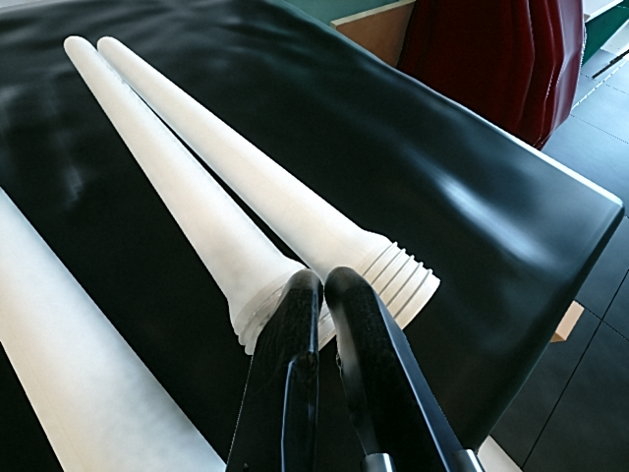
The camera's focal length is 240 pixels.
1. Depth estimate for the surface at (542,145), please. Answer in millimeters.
1005 millimetres
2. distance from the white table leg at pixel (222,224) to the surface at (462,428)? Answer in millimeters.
173 millimetres
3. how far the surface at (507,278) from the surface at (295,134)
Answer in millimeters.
221 millimetres
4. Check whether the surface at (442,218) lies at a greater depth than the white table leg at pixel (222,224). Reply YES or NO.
YES
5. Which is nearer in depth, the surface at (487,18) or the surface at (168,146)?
The surface at (168,146)
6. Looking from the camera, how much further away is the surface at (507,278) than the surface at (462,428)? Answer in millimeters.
45 millimetres
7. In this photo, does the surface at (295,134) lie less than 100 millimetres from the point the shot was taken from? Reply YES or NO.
NO
